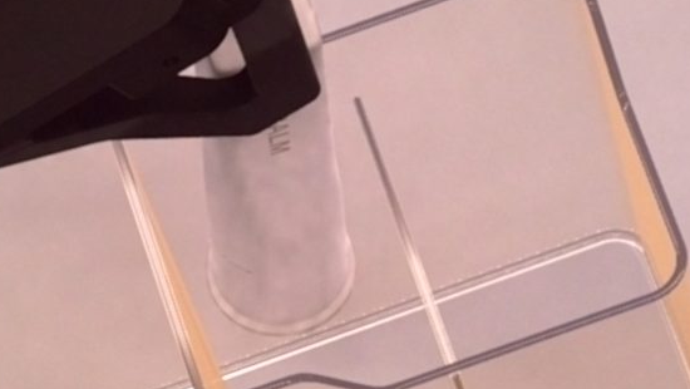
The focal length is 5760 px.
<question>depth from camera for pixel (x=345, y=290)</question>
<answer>98.0cm</answer>
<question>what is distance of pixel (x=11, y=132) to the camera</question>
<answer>81.6cm</answer>
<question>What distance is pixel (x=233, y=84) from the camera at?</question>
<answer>90.3cm</answer>
